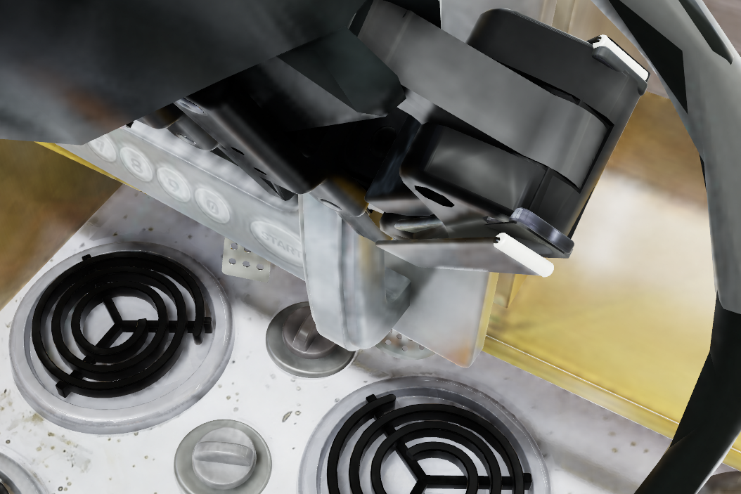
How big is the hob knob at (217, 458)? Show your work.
Real size ≈ 3.5 cm
Edges: (192, 458), (256, 458)
Apparent size = 256 − 192 = 64 px
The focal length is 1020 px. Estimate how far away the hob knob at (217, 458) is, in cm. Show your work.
Distance from the camera = focal length × real size ÷ apparent size = 1020 × 3.5 ÷ 64 = 55.8 cm
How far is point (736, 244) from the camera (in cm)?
8.0
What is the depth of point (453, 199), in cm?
13.5
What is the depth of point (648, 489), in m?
0.098
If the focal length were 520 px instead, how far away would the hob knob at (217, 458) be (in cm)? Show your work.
Distance from the camera = focal length × real size ÷ apparent size = 520 × 3.5 ÷ 64 = 28.4 cm
